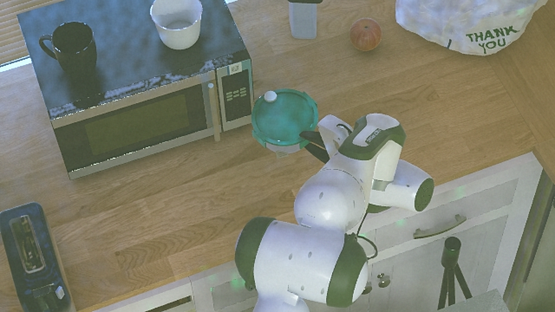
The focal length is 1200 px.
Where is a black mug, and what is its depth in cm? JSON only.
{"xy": [81, 63], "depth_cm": 241.6}
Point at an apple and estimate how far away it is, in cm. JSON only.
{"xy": [367, 37], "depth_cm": 275.9}
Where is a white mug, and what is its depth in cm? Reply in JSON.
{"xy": [183, 27], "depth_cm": 253.5}
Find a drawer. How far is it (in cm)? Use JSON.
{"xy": [450, 220], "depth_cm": 277.0}
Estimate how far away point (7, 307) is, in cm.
248.2
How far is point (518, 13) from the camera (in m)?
2.684
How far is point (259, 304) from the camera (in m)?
1.907
